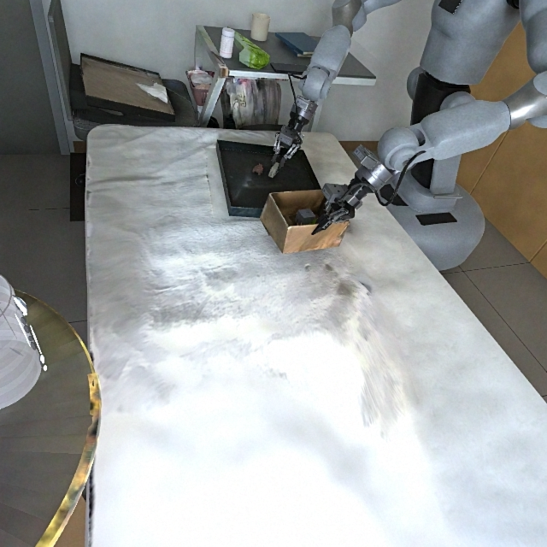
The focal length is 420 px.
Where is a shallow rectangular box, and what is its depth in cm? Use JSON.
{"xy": [101, 87], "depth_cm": 164.3}
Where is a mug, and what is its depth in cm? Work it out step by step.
Position in the image: (261, 28)
Edges: (259, 40), (261, 13)
Size in the image = sqrt((261 - 259)^2 + (40 - 13)^2) = 27 px
True size: about 11.7 cm
Distance from the camera = focal length * true size / size in the image = 420 * 11.7 / 27 = 182.0 cm
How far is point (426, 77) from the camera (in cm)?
143.0
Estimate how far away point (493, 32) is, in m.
1.232
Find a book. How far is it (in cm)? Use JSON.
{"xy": [307, 42], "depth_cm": 181.9}
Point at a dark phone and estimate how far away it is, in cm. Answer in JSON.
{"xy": [285, 69], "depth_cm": 160.5}
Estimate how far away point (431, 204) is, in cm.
171.3
